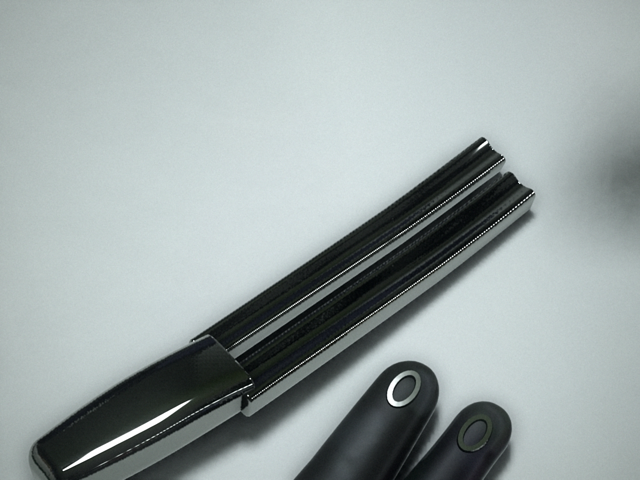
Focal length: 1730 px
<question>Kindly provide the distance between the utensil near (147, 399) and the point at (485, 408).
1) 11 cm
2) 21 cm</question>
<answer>1</answer>
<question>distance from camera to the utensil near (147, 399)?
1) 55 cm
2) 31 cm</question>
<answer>1</answer>
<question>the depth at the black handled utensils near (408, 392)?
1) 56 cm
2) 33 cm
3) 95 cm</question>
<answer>1</answer>
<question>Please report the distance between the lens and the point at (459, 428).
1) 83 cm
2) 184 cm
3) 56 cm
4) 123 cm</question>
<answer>3</answer>
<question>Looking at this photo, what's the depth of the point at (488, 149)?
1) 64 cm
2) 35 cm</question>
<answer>1</answer>
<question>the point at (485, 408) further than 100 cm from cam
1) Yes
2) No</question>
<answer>2</answer>
